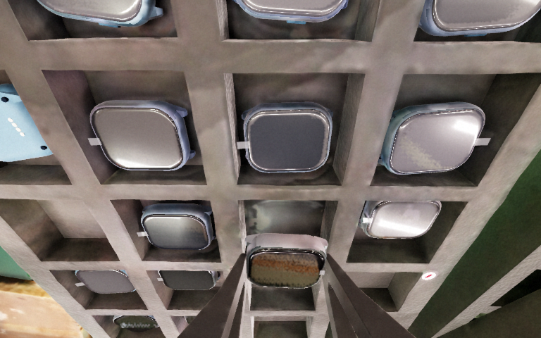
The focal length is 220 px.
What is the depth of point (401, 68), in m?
0.088
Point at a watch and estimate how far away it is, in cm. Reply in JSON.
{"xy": [272, 258], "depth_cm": 11.9}
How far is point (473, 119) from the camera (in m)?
0.106
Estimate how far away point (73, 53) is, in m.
0.086
